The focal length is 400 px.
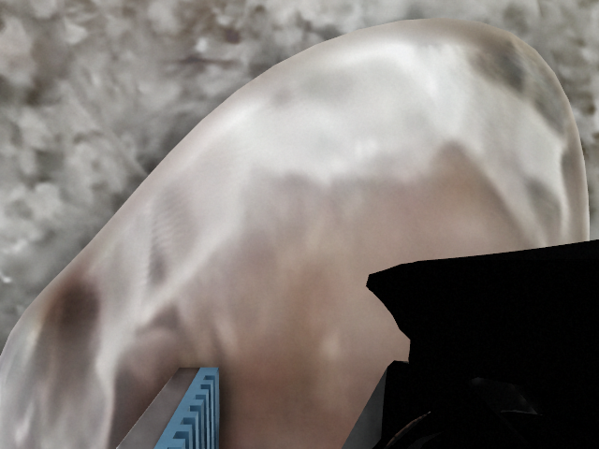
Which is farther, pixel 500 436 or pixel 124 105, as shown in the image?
pixel 124 105

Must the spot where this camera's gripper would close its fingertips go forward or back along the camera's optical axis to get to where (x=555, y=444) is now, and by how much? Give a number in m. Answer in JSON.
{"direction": "back", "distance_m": 0.073}

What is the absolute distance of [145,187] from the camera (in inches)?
4.20

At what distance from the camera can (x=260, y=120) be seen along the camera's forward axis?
0.102m

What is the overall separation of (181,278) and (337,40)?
0.252 feet

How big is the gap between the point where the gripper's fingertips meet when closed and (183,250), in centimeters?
5.2

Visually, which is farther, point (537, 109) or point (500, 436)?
point (537, 109)

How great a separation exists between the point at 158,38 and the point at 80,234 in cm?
6.9

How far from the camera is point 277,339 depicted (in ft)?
0.299

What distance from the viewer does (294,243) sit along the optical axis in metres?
0.094

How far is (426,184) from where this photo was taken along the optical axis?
97 millimetres

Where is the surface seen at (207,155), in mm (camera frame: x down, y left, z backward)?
(-17, 23, -101)

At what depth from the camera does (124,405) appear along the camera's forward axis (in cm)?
9.0

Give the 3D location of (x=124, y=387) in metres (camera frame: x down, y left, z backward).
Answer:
(0.037, 0.039, -0.091)

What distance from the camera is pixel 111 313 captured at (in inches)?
3.70

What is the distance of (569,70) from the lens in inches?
5.25

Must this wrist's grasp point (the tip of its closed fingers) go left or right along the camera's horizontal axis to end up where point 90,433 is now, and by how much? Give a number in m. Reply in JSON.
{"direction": "left", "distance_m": 0.055}

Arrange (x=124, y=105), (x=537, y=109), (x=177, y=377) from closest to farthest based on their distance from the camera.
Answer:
1. (x=177, y=377)
2. (x=537, y=109)
3. (x=124, y=105)

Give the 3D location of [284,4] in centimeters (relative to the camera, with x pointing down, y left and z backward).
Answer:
(-7.4, 0.5, -13.5)

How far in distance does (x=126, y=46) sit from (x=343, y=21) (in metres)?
0.073

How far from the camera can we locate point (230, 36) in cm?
13.4

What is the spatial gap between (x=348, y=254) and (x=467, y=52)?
0.206ft

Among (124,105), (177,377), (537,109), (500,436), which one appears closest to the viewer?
(500,436)

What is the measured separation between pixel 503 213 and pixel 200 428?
0.268 ft

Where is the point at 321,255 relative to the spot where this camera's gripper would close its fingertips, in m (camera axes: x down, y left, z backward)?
(-0.036, 0.003, -0.005)

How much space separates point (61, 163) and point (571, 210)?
148mm
